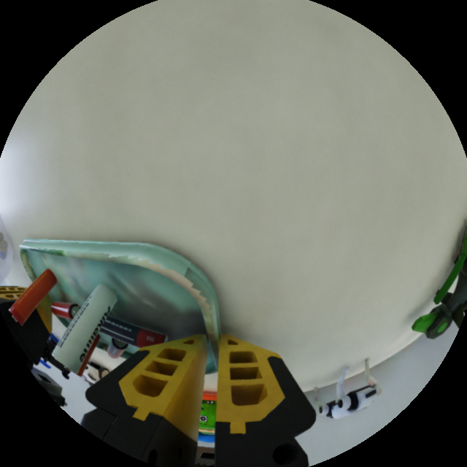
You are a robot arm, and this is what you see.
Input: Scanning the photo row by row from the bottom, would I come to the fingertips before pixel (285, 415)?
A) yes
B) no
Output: B) no
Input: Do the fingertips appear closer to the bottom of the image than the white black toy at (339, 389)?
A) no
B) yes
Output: A) no
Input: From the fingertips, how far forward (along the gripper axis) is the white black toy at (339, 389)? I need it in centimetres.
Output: 0.8 cm
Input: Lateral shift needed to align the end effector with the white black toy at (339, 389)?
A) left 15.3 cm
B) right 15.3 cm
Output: B) right 15.3 cm
